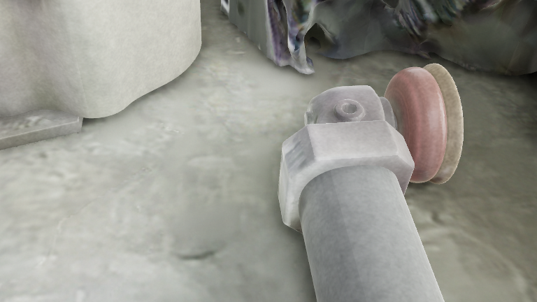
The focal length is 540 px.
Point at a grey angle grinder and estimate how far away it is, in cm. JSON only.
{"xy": [361, 242], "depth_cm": 24.5}
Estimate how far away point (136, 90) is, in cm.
38.1
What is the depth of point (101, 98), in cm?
35.8
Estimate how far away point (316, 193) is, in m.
0.27
